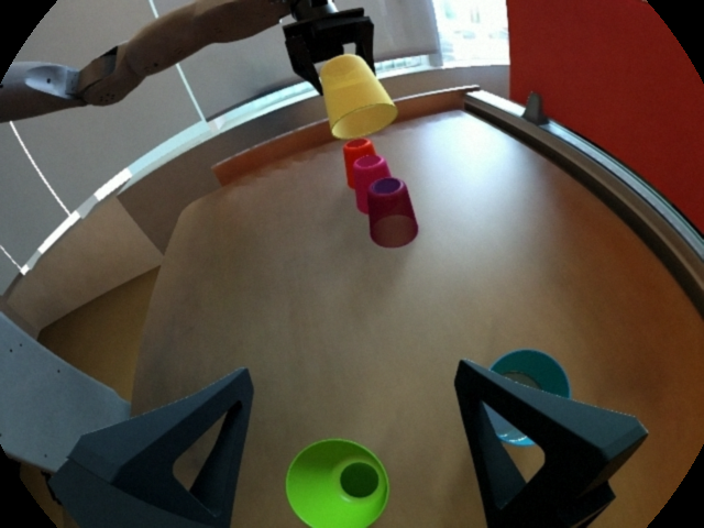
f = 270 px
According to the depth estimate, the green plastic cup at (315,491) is 179 mm from the camera.
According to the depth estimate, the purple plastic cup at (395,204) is 349 mm from the camera.
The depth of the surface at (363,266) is 389 mm.
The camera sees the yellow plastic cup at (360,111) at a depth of 298 mm.
